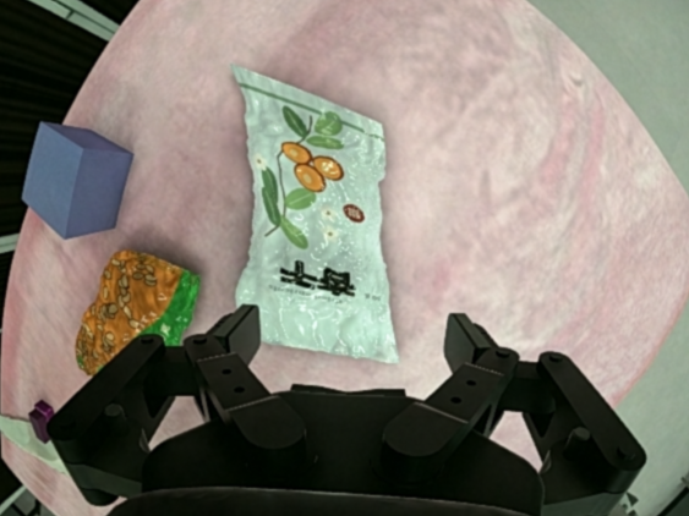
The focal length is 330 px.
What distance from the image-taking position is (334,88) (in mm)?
235

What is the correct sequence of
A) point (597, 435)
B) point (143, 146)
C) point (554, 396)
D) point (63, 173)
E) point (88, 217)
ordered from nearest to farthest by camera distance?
point (597, 435) < point (554, 396) < point (63, 173) < point (88, 217) < point (143, 146)

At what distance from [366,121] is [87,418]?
0.225 meters

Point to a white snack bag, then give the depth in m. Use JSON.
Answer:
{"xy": [335, 226], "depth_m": 0.221}

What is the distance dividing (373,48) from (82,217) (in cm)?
27.9

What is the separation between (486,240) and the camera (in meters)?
0.255

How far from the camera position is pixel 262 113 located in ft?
0.702

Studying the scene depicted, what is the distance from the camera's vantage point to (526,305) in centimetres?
26.5

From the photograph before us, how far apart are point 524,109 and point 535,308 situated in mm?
178

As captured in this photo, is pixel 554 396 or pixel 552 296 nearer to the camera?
pixel 554 396

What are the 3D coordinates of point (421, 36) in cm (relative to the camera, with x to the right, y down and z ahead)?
(6.4, -18.1, 22.2)

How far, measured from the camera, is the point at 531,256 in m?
0.256

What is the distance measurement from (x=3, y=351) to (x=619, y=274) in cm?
86.6

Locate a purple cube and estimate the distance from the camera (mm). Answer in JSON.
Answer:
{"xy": [66, 162], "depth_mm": 185}

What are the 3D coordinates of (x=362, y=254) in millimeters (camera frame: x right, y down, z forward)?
(13, -2, 230)

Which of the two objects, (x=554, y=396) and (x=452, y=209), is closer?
(x=554, y=396)

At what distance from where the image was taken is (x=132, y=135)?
24.7cm

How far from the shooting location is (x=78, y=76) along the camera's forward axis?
1.637 ft

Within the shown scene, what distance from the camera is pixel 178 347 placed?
0.104 meters
